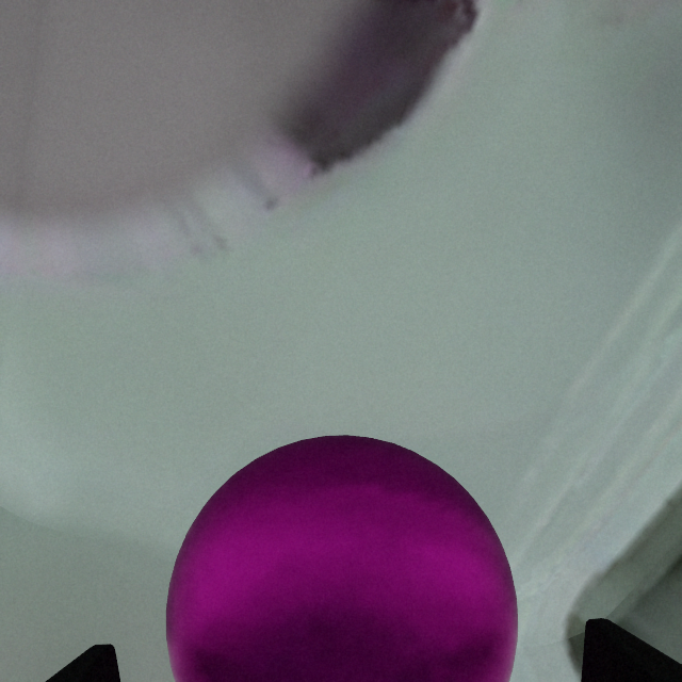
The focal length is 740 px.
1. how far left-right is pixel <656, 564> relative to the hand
Just about 5.9 cm to the right.
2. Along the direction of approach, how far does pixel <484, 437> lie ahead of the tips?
3.2 cm or so.
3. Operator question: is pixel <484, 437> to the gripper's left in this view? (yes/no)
no
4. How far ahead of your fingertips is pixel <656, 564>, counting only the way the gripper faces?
About 2.9 cm along the axis.
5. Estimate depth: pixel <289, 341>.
Somewhere near 12.4 cm.
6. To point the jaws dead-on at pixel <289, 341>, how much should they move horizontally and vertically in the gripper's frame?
That's 1.0 cm to the left and 4.1 cm up.
